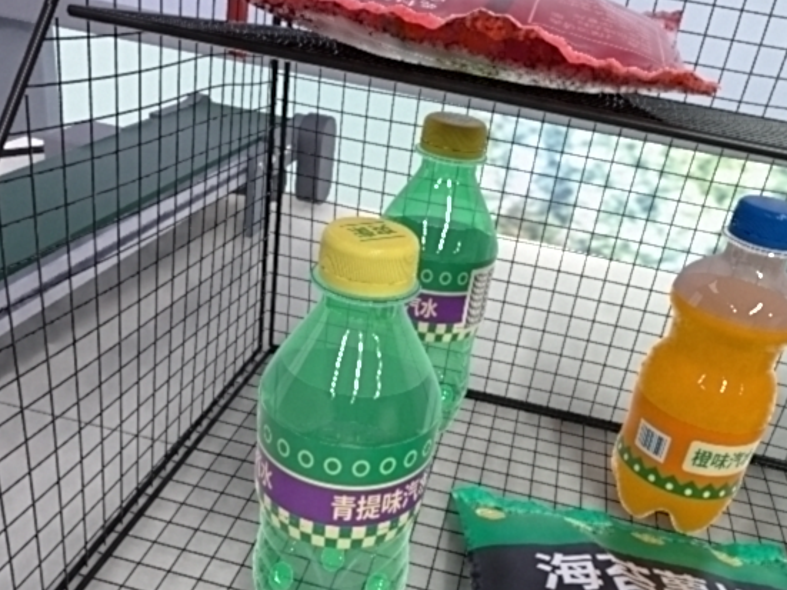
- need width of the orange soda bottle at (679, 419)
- For the orange soda bottle at (679, 419), the width is 0.058 m.
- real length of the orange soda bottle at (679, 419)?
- Measured along its longest side, the orange soda bottle at (679, 419) is about 0.125 m.
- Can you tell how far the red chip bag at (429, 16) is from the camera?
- Measured from the camera, the red chip bag at (429, 16) is 0.177 m away.
